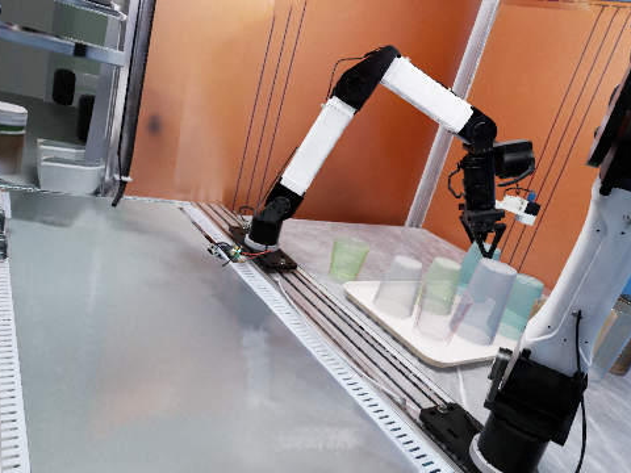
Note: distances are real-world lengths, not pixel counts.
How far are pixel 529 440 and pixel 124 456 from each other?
0.39 metres

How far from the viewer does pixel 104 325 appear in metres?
0.60

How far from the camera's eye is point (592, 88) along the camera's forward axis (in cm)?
122.5

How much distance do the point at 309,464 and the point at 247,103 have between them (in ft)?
3.05

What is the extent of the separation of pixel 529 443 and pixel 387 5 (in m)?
1.16

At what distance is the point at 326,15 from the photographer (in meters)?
1.21

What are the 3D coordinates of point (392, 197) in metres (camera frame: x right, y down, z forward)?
(0.257, -0.130, 1.580)

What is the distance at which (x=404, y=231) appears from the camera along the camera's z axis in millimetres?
1502

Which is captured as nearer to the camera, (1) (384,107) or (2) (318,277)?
(2) (318,277)

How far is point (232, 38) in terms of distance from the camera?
111.4 cm

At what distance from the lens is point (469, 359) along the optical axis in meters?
0.74

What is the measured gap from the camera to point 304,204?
140.1 cm

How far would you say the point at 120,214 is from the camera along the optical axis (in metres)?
0.99

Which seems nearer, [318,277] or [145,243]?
[145,243]

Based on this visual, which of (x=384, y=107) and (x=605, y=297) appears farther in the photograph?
(x=384, y=107)

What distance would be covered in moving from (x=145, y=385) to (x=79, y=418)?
0.257ft

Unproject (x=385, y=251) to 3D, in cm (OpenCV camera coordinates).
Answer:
(18.5, 4.0, 124.5)
